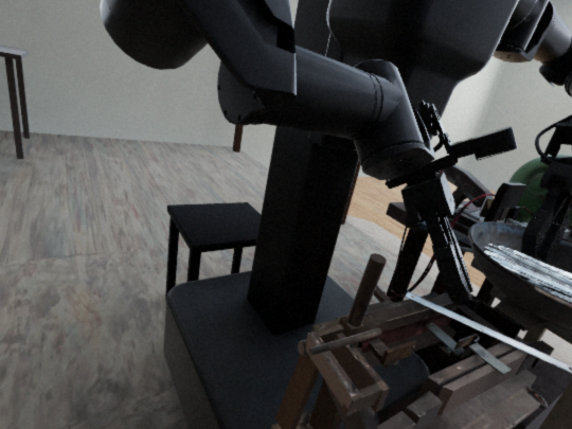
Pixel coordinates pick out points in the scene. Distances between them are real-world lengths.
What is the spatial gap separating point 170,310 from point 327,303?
483 mm

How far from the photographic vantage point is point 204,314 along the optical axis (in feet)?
3.04

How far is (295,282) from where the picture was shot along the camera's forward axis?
84.6 cm

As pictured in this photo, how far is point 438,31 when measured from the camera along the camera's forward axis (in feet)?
1.51

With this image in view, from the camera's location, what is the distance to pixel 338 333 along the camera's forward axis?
0.39m

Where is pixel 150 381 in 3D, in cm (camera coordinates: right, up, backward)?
(-43.0, -53.6, -107.0)

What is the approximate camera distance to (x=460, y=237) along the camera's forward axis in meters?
0.84

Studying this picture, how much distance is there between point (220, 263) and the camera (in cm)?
176.9

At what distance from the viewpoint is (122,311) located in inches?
52.29

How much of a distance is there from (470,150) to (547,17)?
1.535 ft

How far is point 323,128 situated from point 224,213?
39.46 inches

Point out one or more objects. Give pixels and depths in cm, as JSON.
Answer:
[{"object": "black stool", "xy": [204, 225], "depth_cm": 117.1}]

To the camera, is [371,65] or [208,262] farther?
[208,262]

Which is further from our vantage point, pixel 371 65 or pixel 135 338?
pixel 135 338

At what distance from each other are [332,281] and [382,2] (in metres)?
0.92

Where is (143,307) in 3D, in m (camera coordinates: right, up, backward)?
(-0.580, -0.382, -1.369)

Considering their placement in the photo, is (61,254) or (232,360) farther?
(61,254)

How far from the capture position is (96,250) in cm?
168.2
